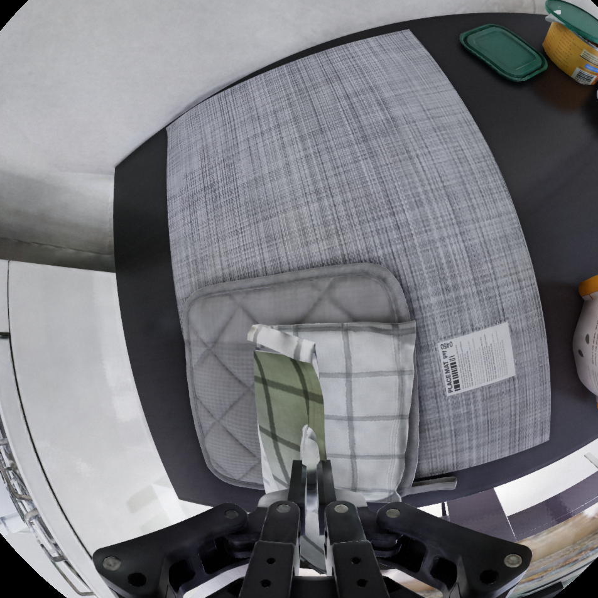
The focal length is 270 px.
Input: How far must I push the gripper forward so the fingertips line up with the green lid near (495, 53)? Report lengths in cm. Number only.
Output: 2.0
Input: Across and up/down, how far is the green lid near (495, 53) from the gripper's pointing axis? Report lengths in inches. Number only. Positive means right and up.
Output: [7.8, 13.7]
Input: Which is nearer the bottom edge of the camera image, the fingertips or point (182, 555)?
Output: point (182, 555)
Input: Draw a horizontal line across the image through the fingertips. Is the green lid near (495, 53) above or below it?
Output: above
